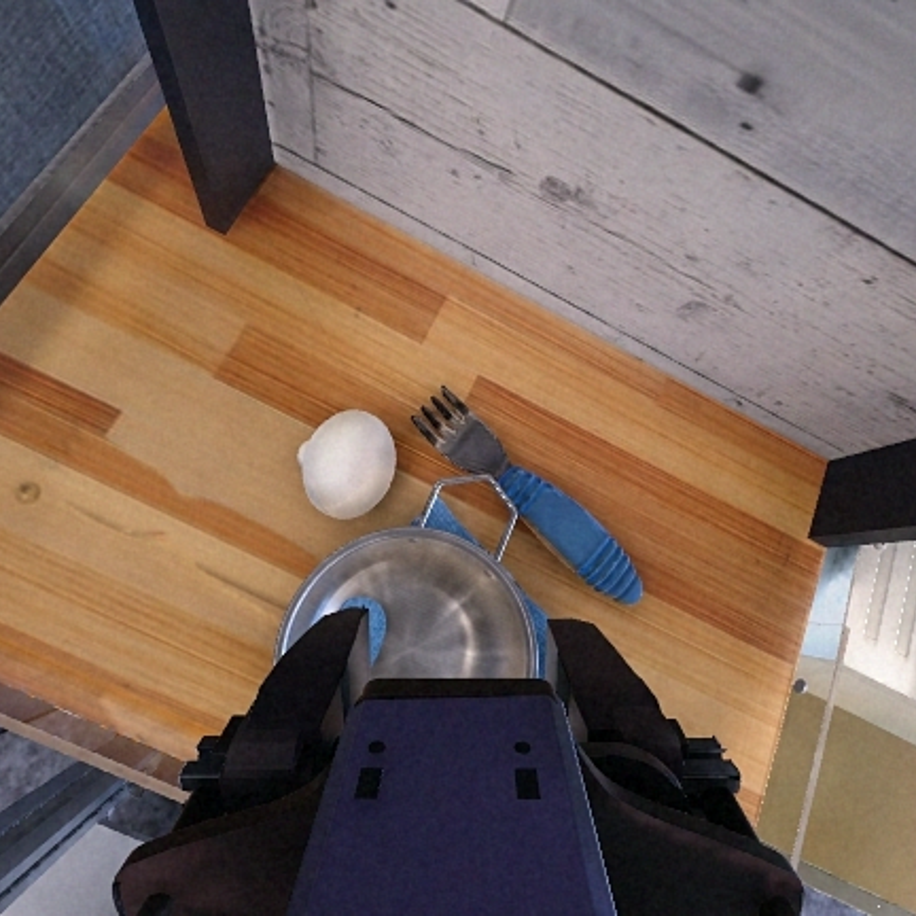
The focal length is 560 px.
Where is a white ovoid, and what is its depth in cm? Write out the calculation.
Pixel: (338, 478)
Endpoints: (307, 492), (390, 436)
Size in the image = sqrt((390 - 307)**2 + (492 - 436)**2) = 100 px
Physical size ~ 4.1 cm
Depth = focal length * physical size / size in the image = 560 * 4.1 / 100 = 23.0 cm
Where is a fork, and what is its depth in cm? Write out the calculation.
Pixel: (543, 499)
Endpoints: (451, 426), (640, 596)
Size in the image = sqrt((640 - 451)**2 + (596 - 426)**2) = 254 px
Physical size ~ 11.7 cm
Depth = focal length * physical size / size in the image = 560 * 11.7 / 254 = 25.8 cm
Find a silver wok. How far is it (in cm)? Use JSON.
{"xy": [406, 569], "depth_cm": 24.0}
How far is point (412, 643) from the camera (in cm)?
23.7
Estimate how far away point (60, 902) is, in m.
0.47
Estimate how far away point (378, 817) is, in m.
0.06
